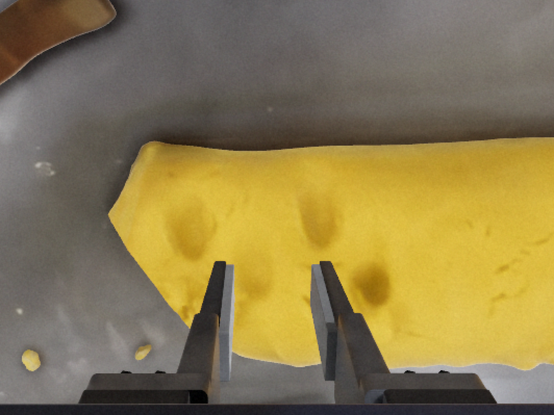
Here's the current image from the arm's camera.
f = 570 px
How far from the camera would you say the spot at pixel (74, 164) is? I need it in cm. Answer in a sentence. Along the camera's viewing axis, the spot at pixel (74, 164) is 34.7 cm out.
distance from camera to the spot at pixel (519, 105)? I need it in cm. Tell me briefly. The spot at pixel (519, 105) sits 33.8 cm from the camera.
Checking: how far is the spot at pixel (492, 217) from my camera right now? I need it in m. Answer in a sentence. Relative to the camera, the spot at pixel (492, 217) sits at a depth of 0.299 m.
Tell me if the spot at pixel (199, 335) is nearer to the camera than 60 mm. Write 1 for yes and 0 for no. 0
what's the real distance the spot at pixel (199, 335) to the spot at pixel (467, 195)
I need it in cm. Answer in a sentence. The straight-line distance between the spot at pixel (199, 335) and the spot at pixel (467, 195) is 19.4 cm.
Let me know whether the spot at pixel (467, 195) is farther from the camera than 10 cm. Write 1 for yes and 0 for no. 1
